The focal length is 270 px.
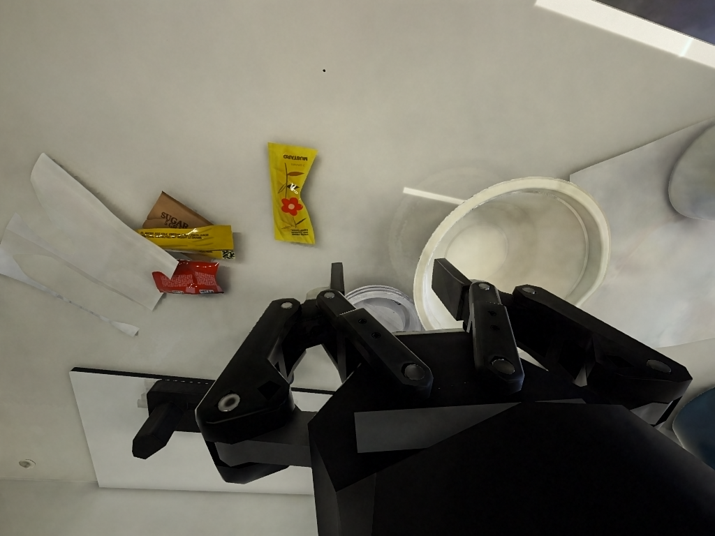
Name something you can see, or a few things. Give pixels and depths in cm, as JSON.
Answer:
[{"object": "yellow packet", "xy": [300, 160], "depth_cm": 20.8}, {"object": "red packet", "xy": [195, 273], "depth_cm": 23.0}, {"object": "white napkin", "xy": [83, 220], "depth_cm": 21.4}]

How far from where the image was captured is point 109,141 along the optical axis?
0.653 ft

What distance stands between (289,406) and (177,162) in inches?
8.53

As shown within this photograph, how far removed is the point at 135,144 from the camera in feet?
0.66

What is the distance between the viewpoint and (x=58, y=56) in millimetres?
177

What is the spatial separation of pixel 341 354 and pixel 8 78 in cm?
28.9

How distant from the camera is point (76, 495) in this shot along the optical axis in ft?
1.10

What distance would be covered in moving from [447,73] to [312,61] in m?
0.10

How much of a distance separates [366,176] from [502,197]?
0.11m

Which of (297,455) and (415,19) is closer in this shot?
(297,455)

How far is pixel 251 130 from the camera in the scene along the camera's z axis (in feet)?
0.67

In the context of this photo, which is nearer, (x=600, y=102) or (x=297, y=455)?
(x=297, y=455)

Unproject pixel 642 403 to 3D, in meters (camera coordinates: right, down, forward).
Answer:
(0.083, 0.039, 0.078)

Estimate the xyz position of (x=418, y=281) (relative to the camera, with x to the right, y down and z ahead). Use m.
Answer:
(0.047, 0.010, 0.204)

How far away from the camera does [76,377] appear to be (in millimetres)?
275

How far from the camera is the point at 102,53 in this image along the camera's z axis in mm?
179

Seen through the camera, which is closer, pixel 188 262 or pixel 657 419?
pixel 657 419

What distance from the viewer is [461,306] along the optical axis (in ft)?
0.45
